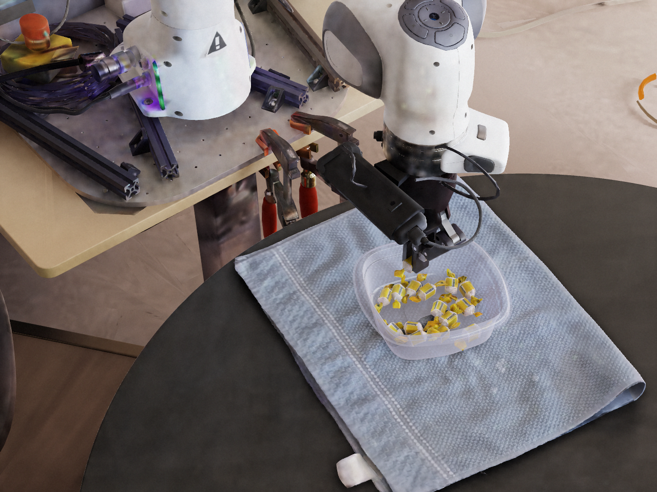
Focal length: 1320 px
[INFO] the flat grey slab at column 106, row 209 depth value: 5.8ft
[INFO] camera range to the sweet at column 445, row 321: 5.1ft
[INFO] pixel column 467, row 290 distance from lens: 5.3ft
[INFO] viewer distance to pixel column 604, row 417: 4.9ft
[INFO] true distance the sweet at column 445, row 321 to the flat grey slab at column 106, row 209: 1.6ft
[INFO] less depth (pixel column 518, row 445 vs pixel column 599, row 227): pixel column 518, row 445
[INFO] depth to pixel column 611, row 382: 4.9ft
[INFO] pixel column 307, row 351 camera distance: 5.1ft
